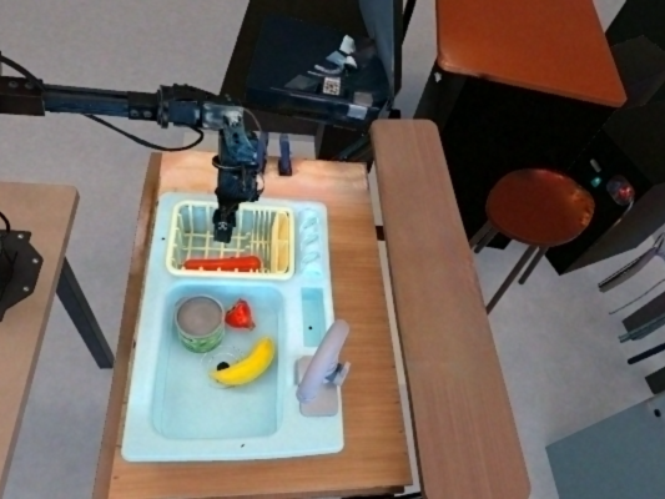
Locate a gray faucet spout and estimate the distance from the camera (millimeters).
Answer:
[338,331], 518 millimeters

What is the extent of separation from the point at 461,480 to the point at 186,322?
1.324ft

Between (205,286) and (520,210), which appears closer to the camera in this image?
(205,286)

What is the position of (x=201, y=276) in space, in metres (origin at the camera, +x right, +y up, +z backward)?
(-0.183, -0.038, -0.726)

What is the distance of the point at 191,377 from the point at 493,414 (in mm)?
408

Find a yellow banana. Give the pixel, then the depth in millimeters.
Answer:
(262, 357), 711 millimeters

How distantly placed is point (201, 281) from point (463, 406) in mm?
394

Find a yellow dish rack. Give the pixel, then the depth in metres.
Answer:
[278, 267], 0.796 metres

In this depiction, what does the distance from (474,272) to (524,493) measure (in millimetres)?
314

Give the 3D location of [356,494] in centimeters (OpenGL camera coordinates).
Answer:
(3.2, -33.0, -69.4)

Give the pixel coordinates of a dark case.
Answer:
(282, 76)

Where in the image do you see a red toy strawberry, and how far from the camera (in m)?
[241, 316], 0.725 m

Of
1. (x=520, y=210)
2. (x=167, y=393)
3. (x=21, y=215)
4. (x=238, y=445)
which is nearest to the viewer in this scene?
(x=238, y=445)

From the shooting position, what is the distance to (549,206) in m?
1.463

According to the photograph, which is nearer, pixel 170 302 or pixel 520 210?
pixel 170 302

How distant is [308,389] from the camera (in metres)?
0.505

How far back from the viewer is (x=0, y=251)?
727 millimetres

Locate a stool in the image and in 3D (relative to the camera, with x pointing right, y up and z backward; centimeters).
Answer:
(550, 222), at (61.1, 7.5, -142.9)

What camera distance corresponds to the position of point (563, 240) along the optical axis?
1.401 m

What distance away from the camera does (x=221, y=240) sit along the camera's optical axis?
693 mm

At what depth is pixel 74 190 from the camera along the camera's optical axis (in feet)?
2.942

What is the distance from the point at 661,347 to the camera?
162.6 cm

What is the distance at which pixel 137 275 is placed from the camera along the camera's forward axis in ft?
2.690
